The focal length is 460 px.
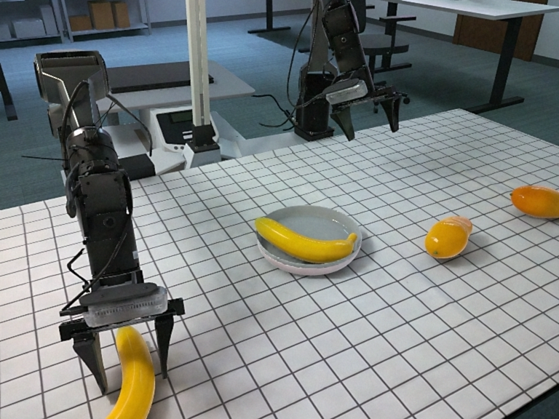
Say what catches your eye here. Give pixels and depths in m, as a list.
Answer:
- pink plate (335,268): 0.755 m
- yellow orange mango (446,241): 0.761 m
- yellow banana (279,231): 0.776 m

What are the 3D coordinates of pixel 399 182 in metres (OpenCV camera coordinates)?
(0.269, -0.059, 1.039)

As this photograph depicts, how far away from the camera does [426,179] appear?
3.457 ft

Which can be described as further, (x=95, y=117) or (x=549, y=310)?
(x=549, y=310)

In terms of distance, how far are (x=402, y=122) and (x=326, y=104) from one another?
0.927 ft

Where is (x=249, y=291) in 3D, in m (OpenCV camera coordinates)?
(-0.047, 0.129, 0.729)

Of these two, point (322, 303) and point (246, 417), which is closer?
point (246, 417)

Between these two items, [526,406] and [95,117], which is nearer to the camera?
[526,406]

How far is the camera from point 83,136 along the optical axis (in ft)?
1.878

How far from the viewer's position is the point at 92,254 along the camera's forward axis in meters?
0.544

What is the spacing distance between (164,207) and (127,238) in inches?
15.75

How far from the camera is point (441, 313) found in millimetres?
687

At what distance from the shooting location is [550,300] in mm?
711

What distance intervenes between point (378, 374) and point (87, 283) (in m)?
0.387

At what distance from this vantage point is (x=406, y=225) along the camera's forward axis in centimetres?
88.8

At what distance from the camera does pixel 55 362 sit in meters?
0.611

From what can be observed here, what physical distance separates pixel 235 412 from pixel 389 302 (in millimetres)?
290

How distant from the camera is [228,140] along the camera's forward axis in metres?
1.409
